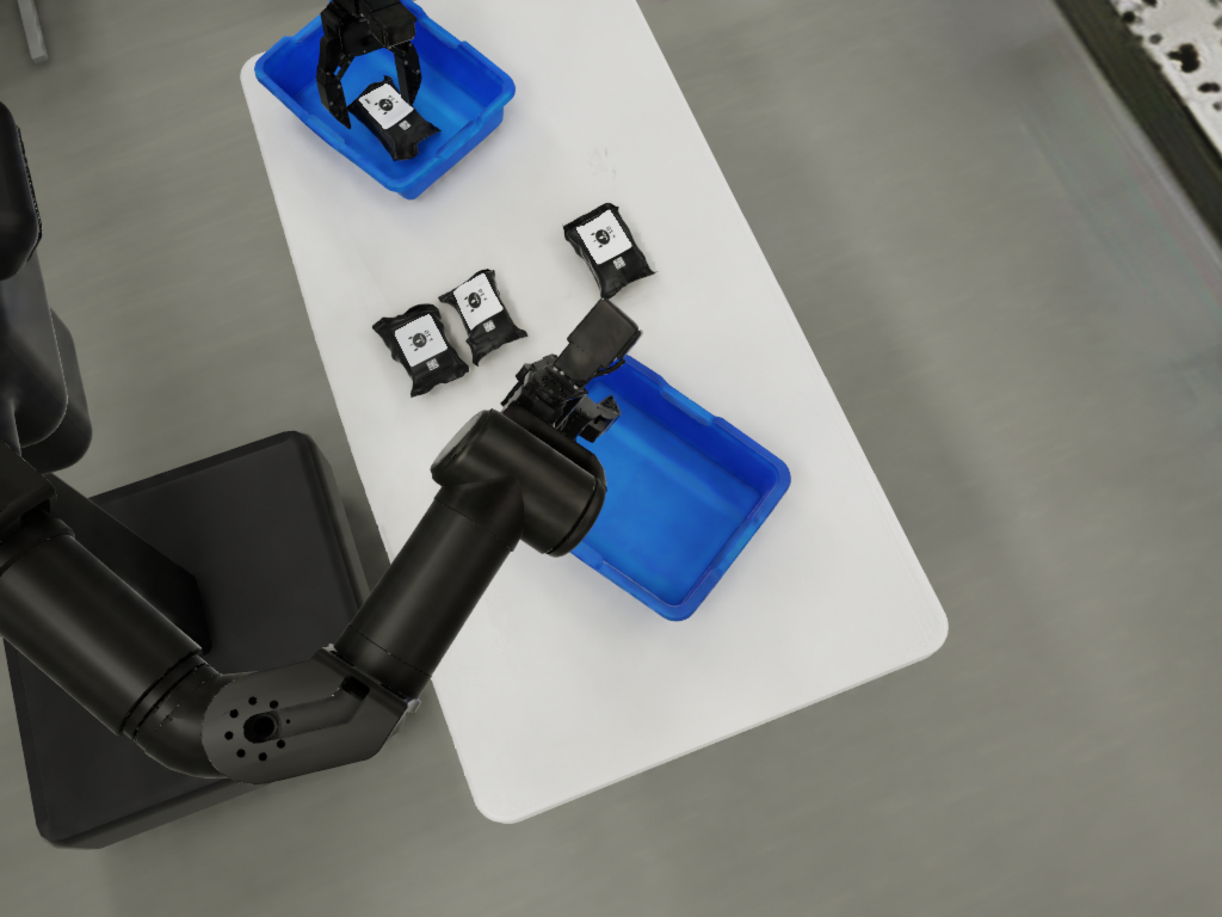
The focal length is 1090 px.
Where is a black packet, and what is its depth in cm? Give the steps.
Location: (383, 115)
Edges: (365, 89), (416, 144)
Size in the image = √((416 - 365)² + (144 - 89)²) = 75 px
Real size ≈ 11.0 cm
Depth = focal length · real size / size in the image = 1090 · 11.0 / 75 = 159.9 cm
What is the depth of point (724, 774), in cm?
198.0
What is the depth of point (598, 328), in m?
0.973
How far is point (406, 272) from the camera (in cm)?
150.3
